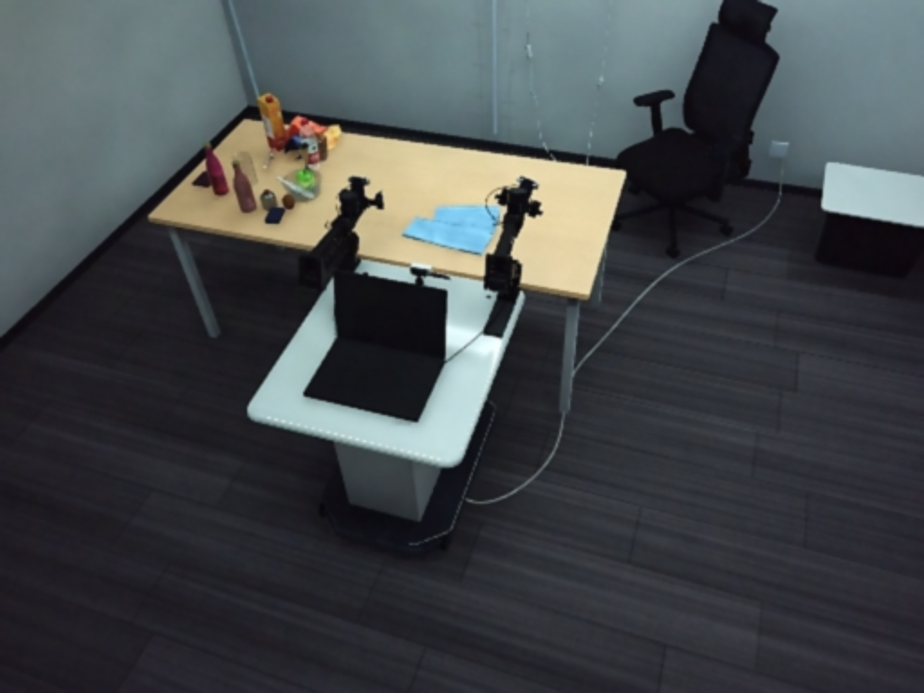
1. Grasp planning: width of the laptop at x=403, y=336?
My estimate is 0.38 metres.
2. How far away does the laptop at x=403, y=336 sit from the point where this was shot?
Roughly 2.44 metres.
